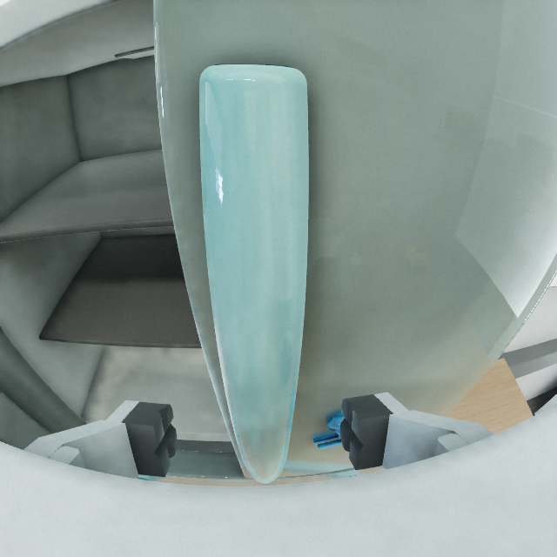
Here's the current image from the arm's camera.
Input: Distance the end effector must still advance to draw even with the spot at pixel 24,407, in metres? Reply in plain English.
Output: The spot at pixel 24,407: 0.084 m.
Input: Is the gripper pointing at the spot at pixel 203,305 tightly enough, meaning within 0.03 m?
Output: No
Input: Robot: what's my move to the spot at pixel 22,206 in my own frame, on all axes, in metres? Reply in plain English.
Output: You'd move 0.192 m left, 0.101 m up and 0.097 m forward.
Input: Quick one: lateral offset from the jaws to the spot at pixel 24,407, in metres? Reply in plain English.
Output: 0.192 m left, approximately.
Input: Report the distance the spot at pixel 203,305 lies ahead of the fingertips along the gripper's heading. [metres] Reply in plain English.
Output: Estimated 0.006 m.
